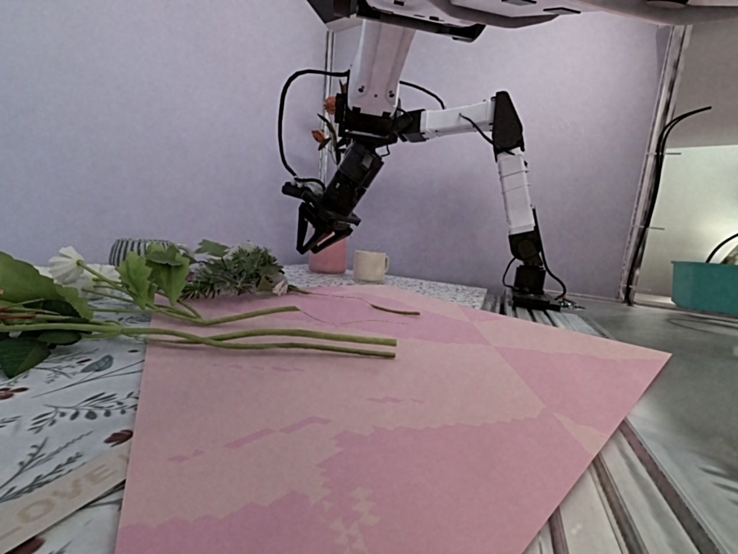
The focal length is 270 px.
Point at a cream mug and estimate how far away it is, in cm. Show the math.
Position in the image: (373, 262)
Endpoints: (369, 282), (372, 251)
Apparent span = √((372 − 369)² + (282 − 251)²) = 31 px
Actual span ≈ 8.7 cm
Distance = focal length × actual span / apparent span = 270 × 8.7 / 31 = 75.8 cm
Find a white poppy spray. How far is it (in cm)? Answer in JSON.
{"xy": [135, 275], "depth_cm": 32.9}
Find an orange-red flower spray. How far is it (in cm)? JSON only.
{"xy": [319, 133], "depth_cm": 87.6}
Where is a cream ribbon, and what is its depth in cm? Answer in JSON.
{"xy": [66, 488], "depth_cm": 11.6}
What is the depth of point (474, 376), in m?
0.24
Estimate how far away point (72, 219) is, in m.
0.52
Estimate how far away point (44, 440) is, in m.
0.14
